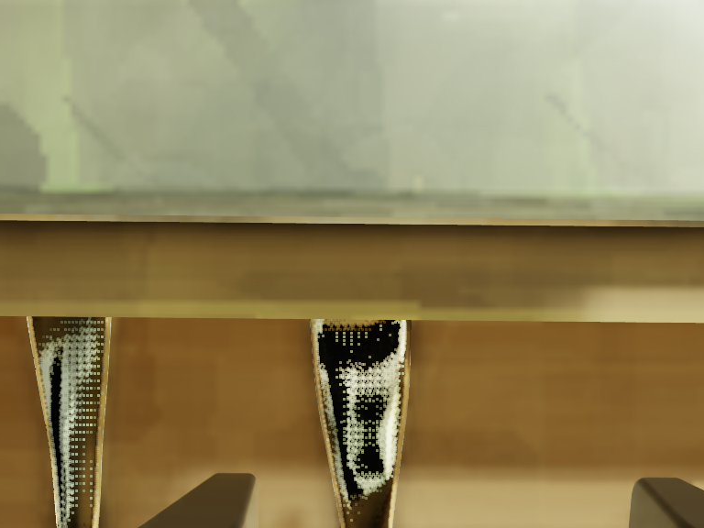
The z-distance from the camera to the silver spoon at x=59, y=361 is 25cm.
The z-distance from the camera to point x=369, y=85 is 5cm.
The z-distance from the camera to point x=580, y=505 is 26cm.
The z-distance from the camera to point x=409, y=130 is 5cm.
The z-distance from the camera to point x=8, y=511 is 26cm.
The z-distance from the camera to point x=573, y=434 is 26cm.
